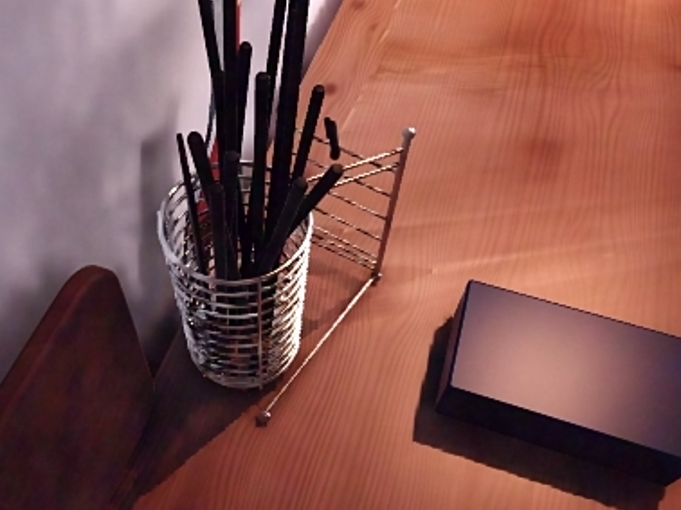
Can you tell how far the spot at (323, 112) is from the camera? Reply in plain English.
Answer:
Estimated at 25.3 in.
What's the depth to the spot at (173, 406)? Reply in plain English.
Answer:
Its depth is about 18.5 in.
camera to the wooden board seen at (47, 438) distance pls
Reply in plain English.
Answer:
12.4 in, roughly.
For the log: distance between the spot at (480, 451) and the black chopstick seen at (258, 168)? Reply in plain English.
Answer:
Best guess: 10.1 in.
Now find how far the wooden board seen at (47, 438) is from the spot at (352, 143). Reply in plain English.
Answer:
~15.4 in
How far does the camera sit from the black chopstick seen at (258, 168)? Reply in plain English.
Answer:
The black chopstick seen at (258, 168) sits about 13.3 in away.
